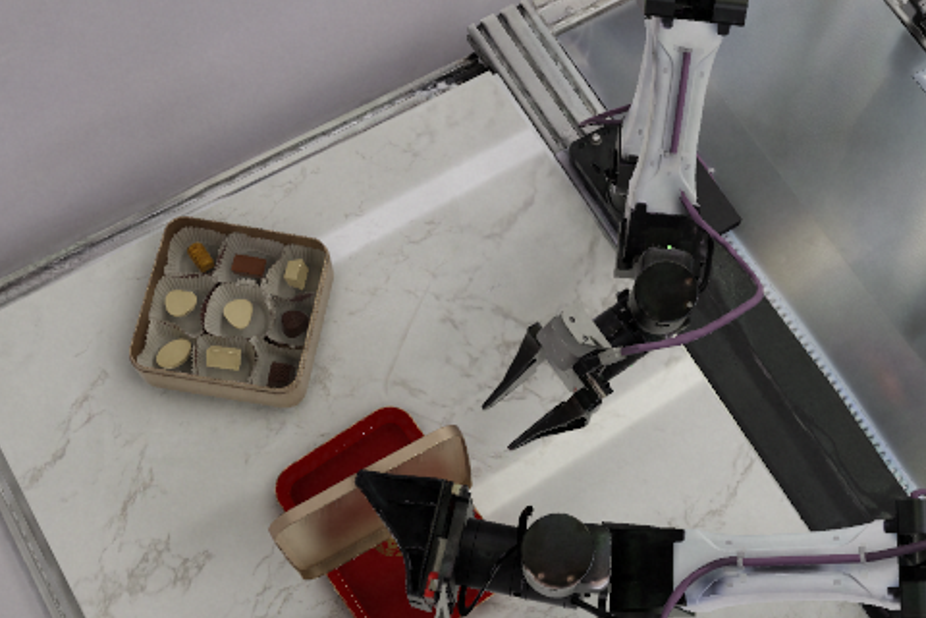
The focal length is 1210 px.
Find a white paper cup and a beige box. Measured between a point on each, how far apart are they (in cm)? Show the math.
White paper cup: pixel (211, 236), depth ≈ 139.4 cm
Beige box: pixel (191, 383), depth ≈ 130.8 cm
Gap in the image plane ≈ 16.5 cm
Depth gap = 139.4 - 130.8 = 8.6 cm
Distance = sqrt(gap in the image plane^2 + depth gap^2) = sqrt(16.5^2 + 8.6^2) = 18.6 cm
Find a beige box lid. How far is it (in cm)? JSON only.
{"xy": [328, 524], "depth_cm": 111.6}
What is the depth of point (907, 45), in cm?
159.5
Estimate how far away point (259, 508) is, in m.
1.308
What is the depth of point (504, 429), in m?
1.365
